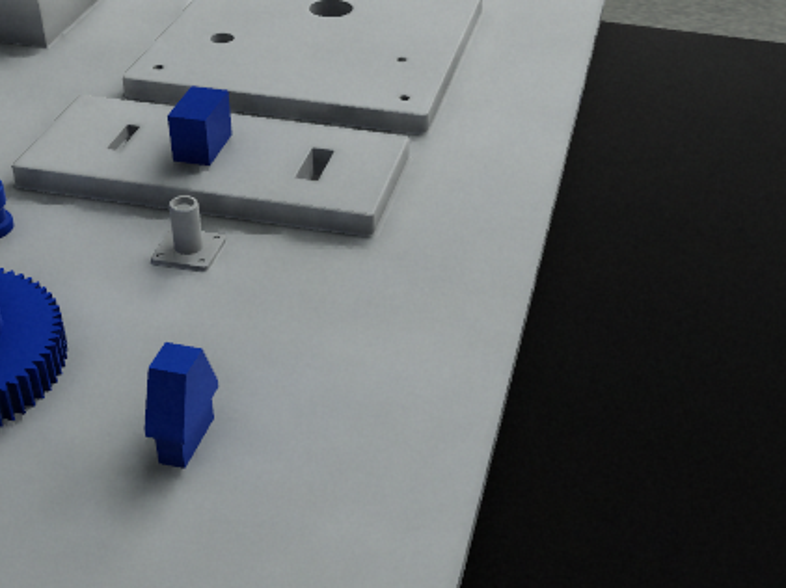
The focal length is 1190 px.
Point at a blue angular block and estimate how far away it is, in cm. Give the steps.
Position in the image: (172, 406)
Edge pixels: (171, 466), (186, 346)
Span in pixels = √((186 - 171)² + (466 - 346)²) = 121 px
Real span ≈ 2.9 cm
Depth = focal length × real span / span in pixels = 1190 × 2.9 / 121 = 28.5 cm
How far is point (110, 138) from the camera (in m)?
0.386
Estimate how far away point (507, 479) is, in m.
0.290
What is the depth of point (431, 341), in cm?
32.1
